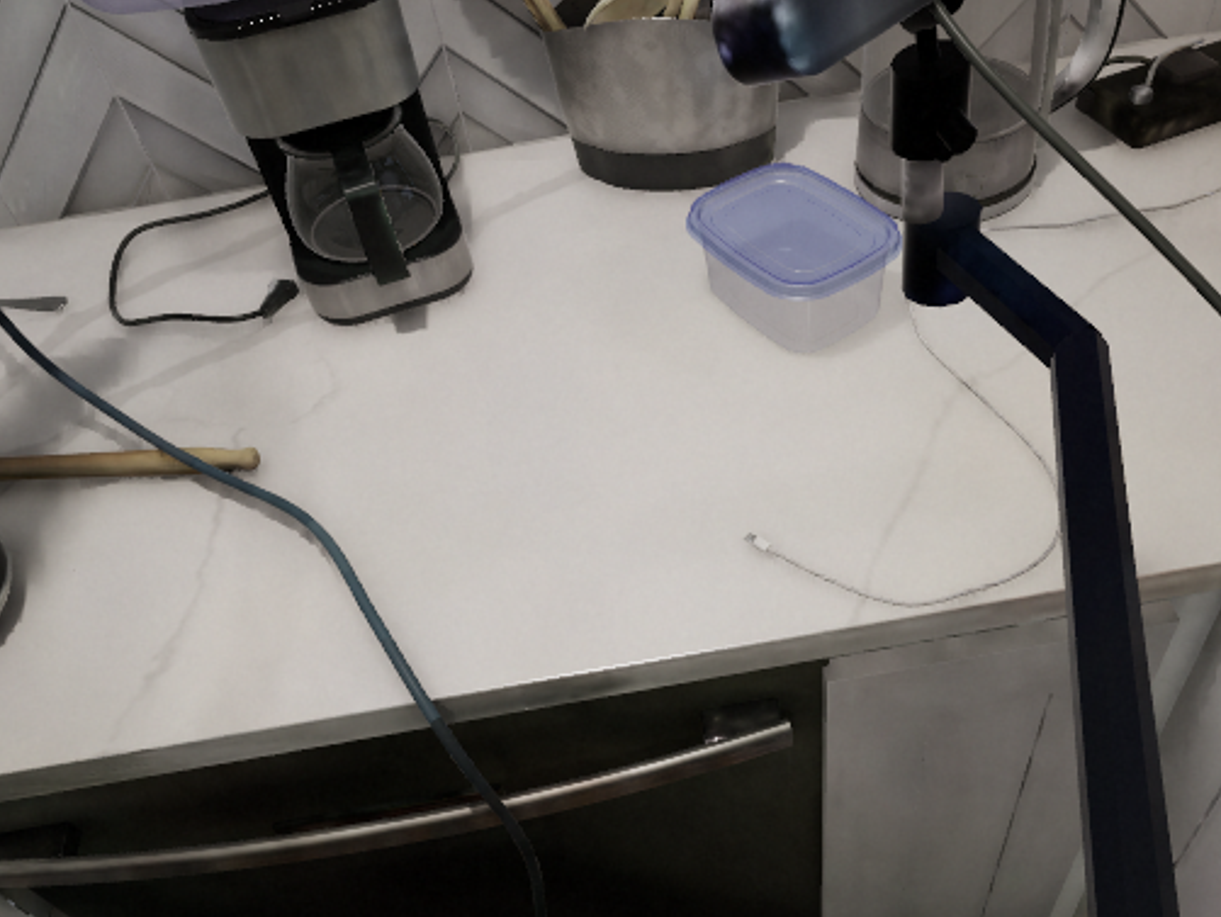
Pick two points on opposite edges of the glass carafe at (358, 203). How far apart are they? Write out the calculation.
Actual size ~ 12.3 cm
Endpoints: (292, 221), (440, 181)
Size in the image = sqrt((440 - 292)**2 + (221 - 181)**2) = 153 px
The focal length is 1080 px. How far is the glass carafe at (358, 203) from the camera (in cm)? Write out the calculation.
Distance from the camera = focal length * actual size / size in the image = 1080 * 12.3 / 153 = 86.8 cm
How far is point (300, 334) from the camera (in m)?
0.91
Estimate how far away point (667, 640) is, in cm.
67.8
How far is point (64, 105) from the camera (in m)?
0.98
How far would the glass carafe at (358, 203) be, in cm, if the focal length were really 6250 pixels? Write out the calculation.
Distance from the camera = focal length * actual size / size in the image = 6250 * 12.3 / 153 = 502.5 cm
